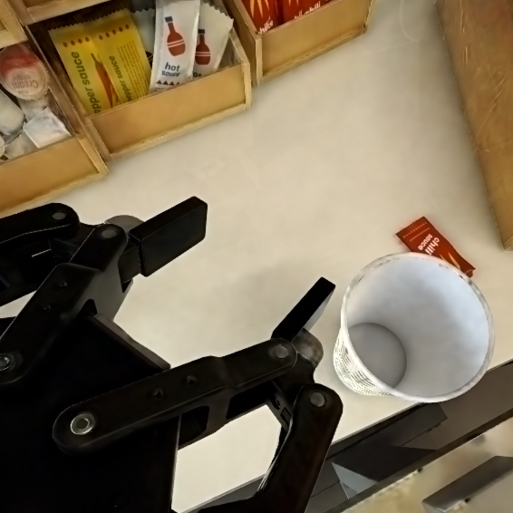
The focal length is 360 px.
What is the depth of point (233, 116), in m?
0.389
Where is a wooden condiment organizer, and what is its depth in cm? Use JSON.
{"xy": [144, 122], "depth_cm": 34.5}
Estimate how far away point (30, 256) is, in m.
0.135
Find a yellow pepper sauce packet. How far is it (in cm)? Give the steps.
Position in the image: (131, 57)
Opposite edges: (103, 64), (143, 48)
Size in pixels = √((143 - 103)² + (64 - 48)²) = 43 px
Real size ≈ 3.8 cm
Distance from the camera = focal length · real size / size in pixels = 360 · 3.8 / 43 = 31.8 cm
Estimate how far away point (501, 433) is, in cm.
43.4
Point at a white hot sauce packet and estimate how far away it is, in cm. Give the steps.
Position in the image: (175, 30)
Opposite edges: (155, 39), (196, 41)
Size in pixels = √((196 - 155)² + (41 - 39)²) = 41 px
Real size ≈ 3.6 cm
Distance from the camera = focal length · real size / size in pixels = 360 · 3.6 / 41 = 31.6 cm
